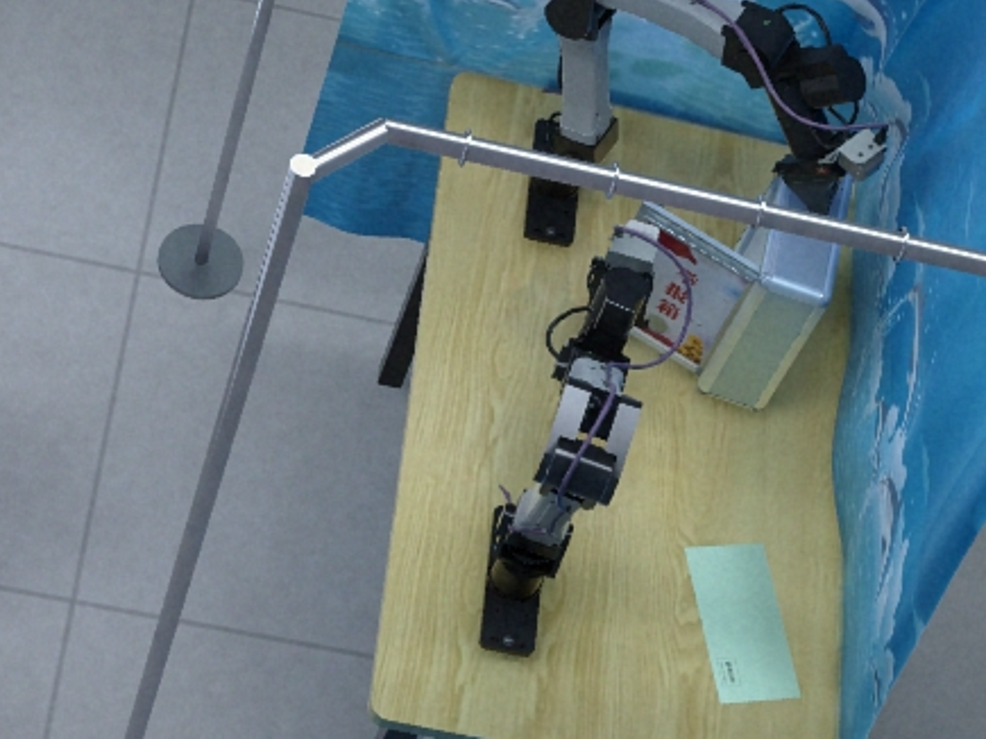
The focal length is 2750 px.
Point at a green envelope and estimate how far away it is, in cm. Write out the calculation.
Position in the image: (740, 651)
Edge pixels: (724, 546), (760, 700)
Apparent size = sqrt((760 - 724)**2 + (700 - 546)**2) = 158 px
True size ~ 21.3 cm
Distance from the camera = focal length * true size / apparent size = 2750 * 21.3 / 158 = 370.7 cm
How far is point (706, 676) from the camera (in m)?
3.451
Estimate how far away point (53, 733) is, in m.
3.998
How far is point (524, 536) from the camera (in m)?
3.320
